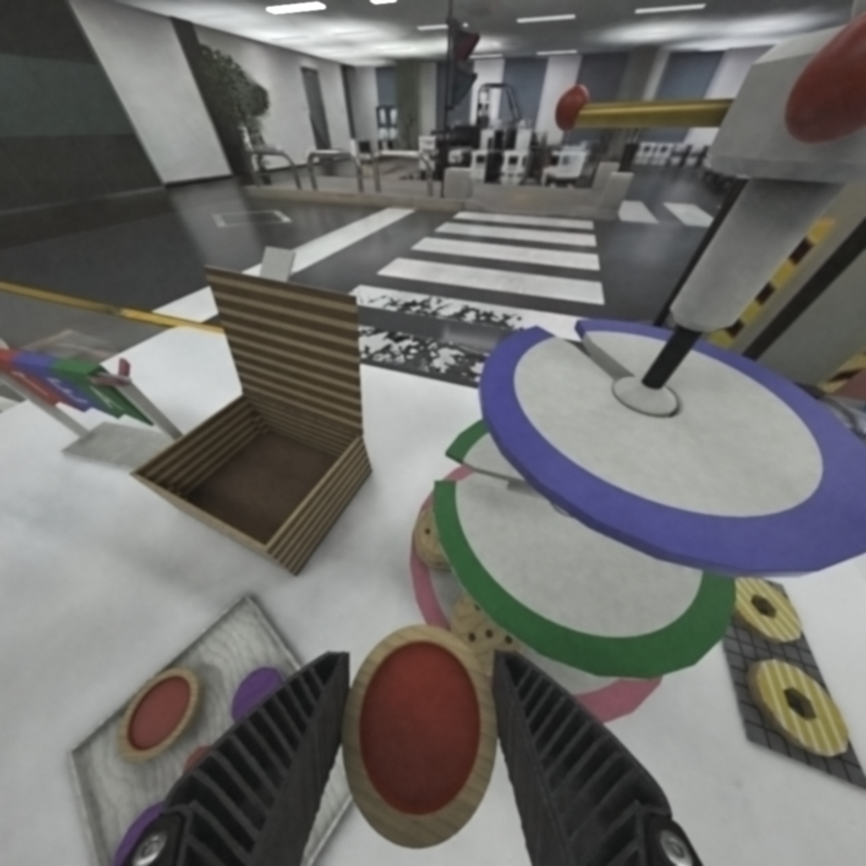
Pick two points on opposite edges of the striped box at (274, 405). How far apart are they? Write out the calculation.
True size ≈ 24.6 cm
Edge pixels: (227, 536), (317, 287)
Apparent size = √((317 − 227)² + (536 − 287)²) = 265 px
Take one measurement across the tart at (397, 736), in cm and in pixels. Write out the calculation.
True size ≈ 5.1 cm
Edge pixels: (341, 736), (497, 736)
Apparent size = 497 − 341 = 156 px
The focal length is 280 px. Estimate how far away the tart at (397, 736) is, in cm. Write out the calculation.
Distance from the camera = focal length × true size ÷ apparent size = 280 × 5.1 ÷ 156 = 9.2 cm
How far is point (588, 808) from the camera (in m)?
0.07
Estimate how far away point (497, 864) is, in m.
0.18
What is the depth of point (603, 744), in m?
0.07
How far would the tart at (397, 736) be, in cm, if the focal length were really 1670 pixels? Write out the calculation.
Distance from the camera = focal length × true size ÷ apparent size = 1670 × 5.1 ÷ 156 = 54.6 cm
